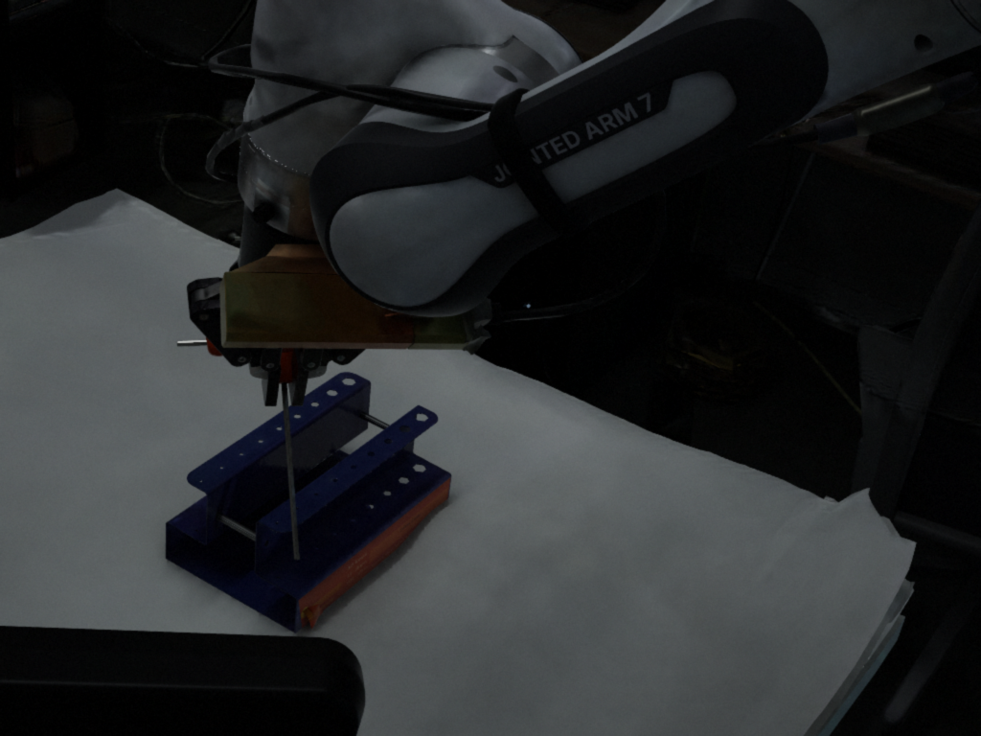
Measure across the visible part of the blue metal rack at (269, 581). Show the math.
Physical span ≈ 13.5 cm
Opposite edges: (250, 432), (375, 566)
Apparent span = √((375 - 250)² + (566 - 432)²) = 183 px
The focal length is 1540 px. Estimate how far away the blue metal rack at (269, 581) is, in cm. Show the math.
Distance from the camera = focal length · physical span / apparent span = 1540 · 13.5 / 183 = 113.6 cm
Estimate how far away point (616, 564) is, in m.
1.185
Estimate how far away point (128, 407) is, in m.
1.280
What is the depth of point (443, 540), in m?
1.174
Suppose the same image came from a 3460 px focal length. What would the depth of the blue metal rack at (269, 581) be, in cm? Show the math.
Distance from the camera = focal length · physical span / apparent span = 3460 · 13.5 / 183 = 255.2 cm
